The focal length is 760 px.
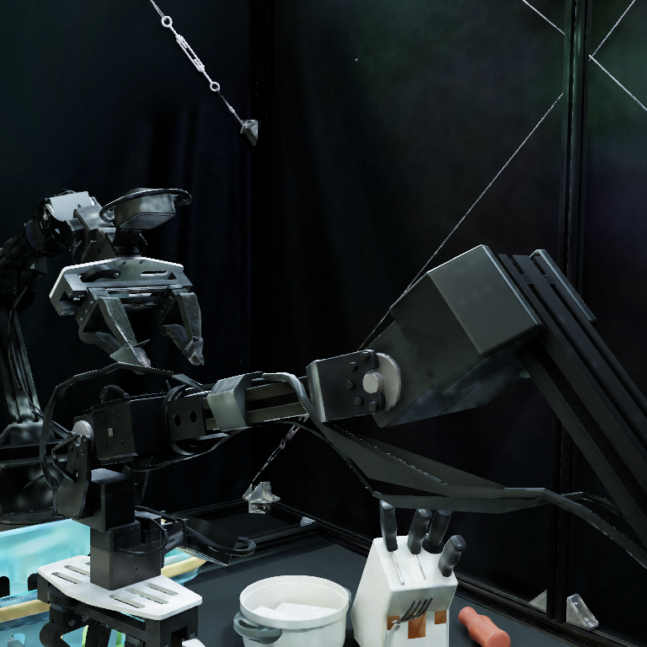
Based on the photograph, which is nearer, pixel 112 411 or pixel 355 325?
pixel 112 411

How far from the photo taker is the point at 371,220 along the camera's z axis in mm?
1102

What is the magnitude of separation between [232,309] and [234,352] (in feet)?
0.240

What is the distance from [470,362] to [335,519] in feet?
3.070

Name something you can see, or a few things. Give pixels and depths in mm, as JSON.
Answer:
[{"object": "toy kitchen knife", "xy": [417, 526], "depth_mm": 753}, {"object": "toy bottle", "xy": [486, 630], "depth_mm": 814}, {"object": "black knife handle", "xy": [391, 527], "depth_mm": 742}]

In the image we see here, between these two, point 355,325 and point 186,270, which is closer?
point 355,325

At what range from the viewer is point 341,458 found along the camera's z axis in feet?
3.837

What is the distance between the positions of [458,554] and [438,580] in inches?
1.62

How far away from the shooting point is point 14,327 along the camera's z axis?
108.1 centimetres

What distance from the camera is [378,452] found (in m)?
0.350

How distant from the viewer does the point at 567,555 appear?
2.805ft

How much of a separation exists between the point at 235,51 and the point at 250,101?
0.082m

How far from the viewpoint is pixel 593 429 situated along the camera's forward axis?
30.3cm

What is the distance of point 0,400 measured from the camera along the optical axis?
1.106 meters

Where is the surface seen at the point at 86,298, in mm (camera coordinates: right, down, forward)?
(-228, -24, 731)

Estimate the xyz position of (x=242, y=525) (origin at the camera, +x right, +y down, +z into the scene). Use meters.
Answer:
(-0.132, 0.328, 1.236)

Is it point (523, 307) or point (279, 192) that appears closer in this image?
point (523, 307)

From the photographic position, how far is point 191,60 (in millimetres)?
1197
